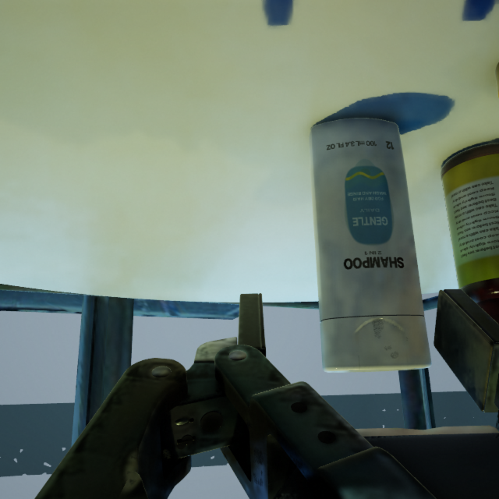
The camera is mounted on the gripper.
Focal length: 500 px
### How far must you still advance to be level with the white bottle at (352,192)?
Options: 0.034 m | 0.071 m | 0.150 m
0.071 m

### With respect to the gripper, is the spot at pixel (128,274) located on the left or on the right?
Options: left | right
left

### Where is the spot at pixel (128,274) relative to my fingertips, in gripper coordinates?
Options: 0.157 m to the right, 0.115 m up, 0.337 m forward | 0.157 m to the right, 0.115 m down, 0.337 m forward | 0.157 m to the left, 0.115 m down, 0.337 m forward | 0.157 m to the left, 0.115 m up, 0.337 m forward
0.157 m to the left, 0.115 m down, 0.337 m forward

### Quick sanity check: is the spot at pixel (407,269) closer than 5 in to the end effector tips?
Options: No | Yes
Yes

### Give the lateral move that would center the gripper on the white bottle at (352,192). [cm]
1.6 cm to the right.

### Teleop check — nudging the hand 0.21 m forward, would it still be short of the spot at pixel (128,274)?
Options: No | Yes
Yes

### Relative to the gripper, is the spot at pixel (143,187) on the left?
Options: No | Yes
Yes

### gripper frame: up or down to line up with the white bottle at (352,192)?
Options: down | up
up

